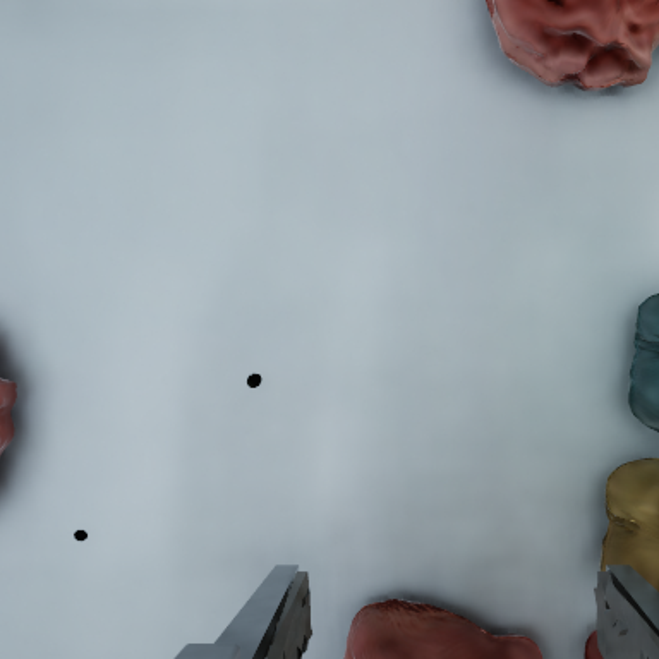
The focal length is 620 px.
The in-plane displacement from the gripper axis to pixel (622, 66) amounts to 4.0 centimetres right and 11.3 centimetres up.
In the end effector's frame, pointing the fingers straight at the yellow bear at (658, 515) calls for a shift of 4.6 centimetres right and 1.3 centimetres up.
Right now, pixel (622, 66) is 12.2 centimetres from the gripper tips.
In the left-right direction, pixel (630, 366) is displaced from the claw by 4.5 centimetres right.
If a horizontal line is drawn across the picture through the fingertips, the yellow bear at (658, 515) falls above it.
